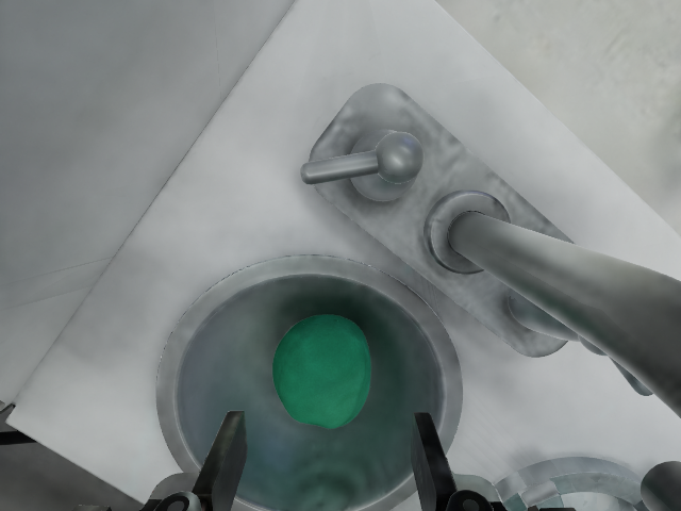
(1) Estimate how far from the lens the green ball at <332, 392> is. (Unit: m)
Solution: Approximately 0.216 metres
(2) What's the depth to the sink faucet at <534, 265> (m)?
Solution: Approximately 0.103 metres
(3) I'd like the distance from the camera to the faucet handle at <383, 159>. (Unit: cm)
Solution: Approximately 12.4 centimetres
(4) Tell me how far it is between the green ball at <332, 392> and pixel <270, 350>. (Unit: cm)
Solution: Approximately 7.1 centimetres
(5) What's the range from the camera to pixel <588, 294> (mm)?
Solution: Approximately 81 millimetres
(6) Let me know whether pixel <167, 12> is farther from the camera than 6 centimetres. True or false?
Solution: True
